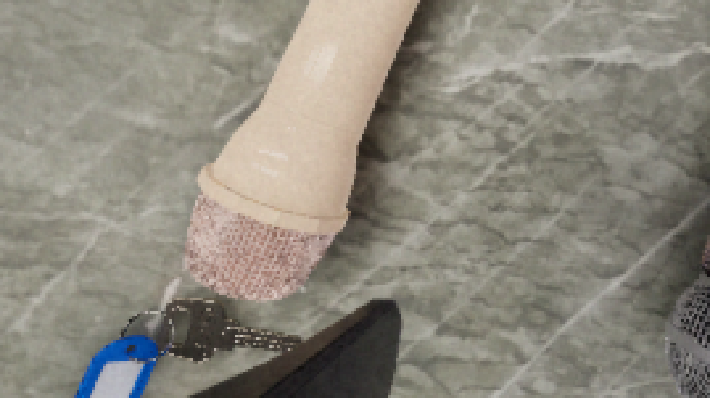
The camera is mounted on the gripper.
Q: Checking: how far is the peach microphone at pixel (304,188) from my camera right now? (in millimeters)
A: 192 mm
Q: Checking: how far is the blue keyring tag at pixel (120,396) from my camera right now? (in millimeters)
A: 260 mm
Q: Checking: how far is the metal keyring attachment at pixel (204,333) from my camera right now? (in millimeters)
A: 252 mm
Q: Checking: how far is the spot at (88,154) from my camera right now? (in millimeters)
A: 247 mm
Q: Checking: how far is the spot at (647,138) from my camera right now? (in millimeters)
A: 210 mm
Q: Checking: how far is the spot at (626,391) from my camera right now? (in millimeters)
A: 237 mm
